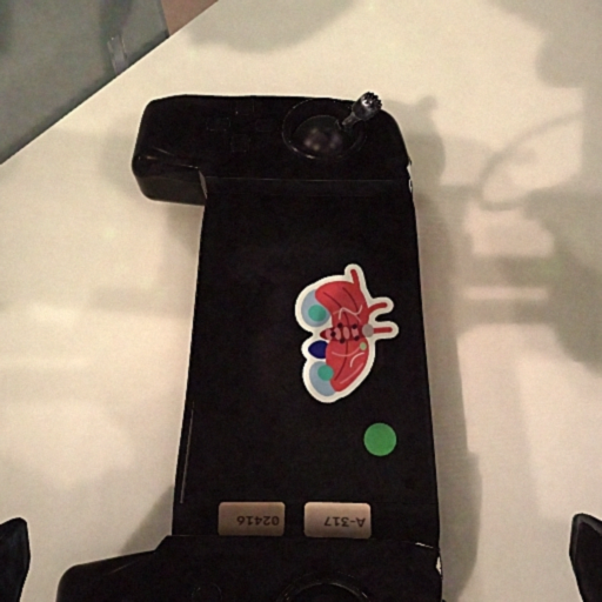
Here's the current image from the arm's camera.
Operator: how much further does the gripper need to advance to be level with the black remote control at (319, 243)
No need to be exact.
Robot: 13 cm
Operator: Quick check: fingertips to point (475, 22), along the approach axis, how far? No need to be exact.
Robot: 24 cm
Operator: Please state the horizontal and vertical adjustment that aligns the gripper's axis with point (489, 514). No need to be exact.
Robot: 6 cm to the right, 5 cm down
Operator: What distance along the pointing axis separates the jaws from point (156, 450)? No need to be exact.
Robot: 11 cm
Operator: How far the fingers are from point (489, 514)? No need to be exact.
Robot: 12 cm
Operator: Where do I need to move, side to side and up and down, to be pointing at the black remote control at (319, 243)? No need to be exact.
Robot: 1 cm to the right, 4 cm up
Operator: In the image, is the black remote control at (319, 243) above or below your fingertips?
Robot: above
